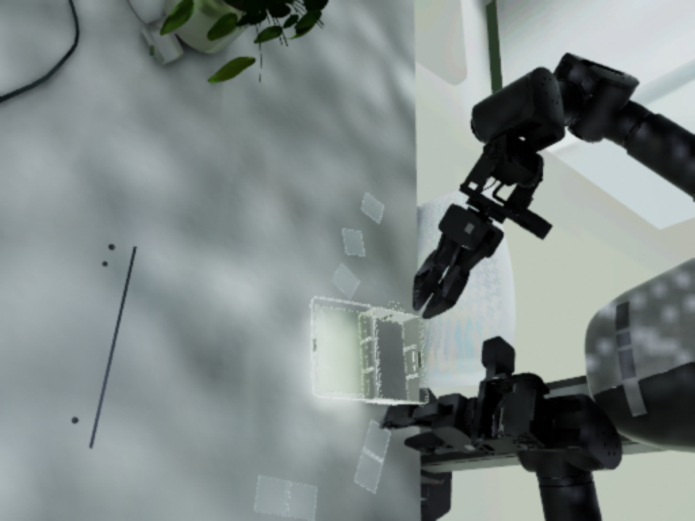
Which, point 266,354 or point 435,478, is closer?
point 266,354

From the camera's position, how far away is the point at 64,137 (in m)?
0.84

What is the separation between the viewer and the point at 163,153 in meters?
0.94

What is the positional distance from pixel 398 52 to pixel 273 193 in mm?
612

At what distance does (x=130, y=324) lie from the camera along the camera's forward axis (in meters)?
0.82

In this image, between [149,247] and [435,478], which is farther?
[435,478]

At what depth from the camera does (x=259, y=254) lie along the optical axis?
995mm

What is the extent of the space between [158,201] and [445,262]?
444mm

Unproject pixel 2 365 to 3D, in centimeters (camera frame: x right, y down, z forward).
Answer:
(-39.8, 12.1, 70.1)

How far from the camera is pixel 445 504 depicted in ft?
5.62

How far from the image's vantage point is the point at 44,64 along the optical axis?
85.4 cm

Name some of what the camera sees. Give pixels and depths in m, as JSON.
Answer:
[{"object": "clear short divider", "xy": [349, 242], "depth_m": 1.140}, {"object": "green potted plant", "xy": [198, 29], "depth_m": 0.998}, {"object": "clear long divider", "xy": [376, 452], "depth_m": 1.017}, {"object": "clear plastic box", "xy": [390, 356], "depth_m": 1.114}, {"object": "white power adapter", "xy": [163, 46], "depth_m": 0.982}]

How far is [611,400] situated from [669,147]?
1.412ft

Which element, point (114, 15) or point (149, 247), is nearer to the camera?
point (149, 247)

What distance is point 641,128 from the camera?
1038mm

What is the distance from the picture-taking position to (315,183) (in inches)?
44.59

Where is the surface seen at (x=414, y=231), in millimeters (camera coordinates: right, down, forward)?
(141, -61, 1281)

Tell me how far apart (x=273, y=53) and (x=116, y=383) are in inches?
27.47
